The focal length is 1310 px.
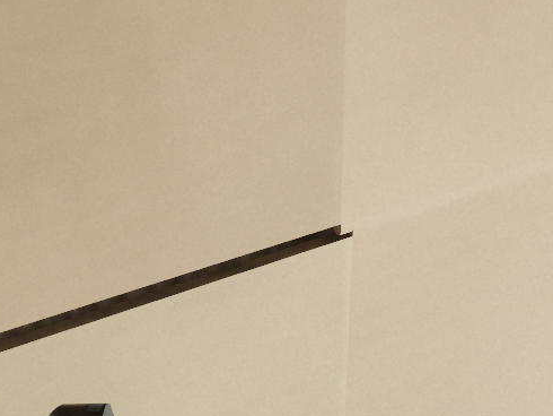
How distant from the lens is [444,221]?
0.289 m

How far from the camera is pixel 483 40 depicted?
0.882 ft

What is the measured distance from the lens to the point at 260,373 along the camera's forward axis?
28.3 centimetres

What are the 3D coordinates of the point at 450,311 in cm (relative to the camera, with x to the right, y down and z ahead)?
(4.1, 2.4, 30.6)

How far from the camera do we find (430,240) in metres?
0.290

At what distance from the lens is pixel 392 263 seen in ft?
0.942

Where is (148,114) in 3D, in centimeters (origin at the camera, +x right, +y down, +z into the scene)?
(-2.3, -1.6, 23.7)

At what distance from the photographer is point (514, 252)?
307 mm

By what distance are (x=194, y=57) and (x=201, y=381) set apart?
0.074m

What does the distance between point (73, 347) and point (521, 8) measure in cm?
11.4

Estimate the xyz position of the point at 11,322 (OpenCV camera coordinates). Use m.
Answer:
(-0.048, 0.021, 0.244)

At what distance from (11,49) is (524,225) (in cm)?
13.5

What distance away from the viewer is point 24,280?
0.789ft

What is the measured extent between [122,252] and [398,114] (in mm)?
63

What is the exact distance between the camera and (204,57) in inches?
9.34

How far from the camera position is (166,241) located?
0.828 ft
